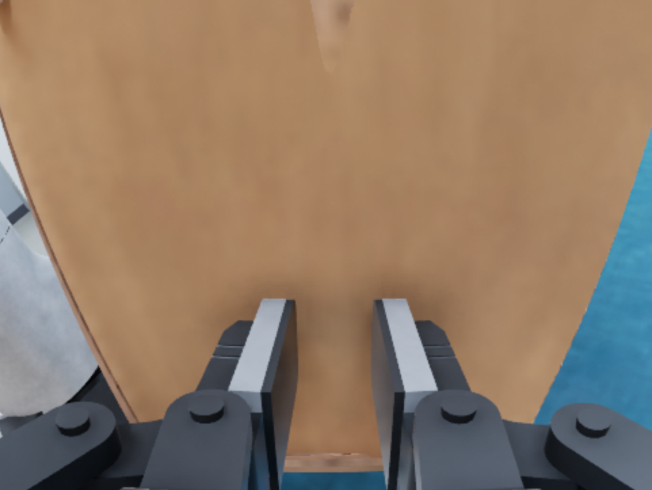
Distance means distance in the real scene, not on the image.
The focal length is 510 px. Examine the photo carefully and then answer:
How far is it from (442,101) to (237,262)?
53 mm

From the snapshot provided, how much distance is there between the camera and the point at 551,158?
0.291 ft

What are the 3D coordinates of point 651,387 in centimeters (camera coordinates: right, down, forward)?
(17.9, 8.2, 23.5)

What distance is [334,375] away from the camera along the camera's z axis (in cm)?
13.3

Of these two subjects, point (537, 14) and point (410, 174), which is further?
point (410, 174)

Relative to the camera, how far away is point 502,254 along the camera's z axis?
0.339 feet

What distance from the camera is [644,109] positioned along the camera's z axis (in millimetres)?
81

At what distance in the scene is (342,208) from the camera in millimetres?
98

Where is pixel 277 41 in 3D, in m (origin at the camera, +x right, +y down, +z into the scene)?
(-0.008, -0.032, 0.076)

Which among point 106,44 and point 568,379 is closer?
point 106,44

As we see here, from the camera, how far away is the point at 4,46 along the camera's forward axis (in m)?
0.073

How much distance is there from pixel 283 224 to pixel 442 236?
32mm

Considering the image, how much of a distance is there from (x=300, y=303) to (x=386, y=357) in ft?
0.116

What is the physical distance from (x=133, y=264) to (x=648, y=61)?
111 millimetres

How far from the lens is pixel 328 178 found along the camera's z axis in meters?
0.093

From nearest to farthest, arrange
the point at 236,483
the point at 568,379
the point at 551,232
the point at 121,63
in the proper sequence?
1. the point at 236,483
2. the point at 121,63
3. the point at 551,232
4. the point at 568,379

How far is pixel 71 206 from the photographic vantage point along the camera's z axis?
95 mm

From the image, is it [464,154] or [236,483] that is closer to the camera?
[236,483]

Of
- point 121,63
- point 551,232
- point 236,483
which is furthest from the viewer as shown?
point 551,232

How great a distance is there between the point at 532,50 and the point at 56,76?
0.081m

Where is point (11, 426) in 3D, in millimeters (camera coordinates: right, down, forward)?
(-290, 172, 391)

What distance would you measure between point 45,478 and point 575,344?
0.295m

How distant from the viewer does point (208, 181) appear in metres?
0.092
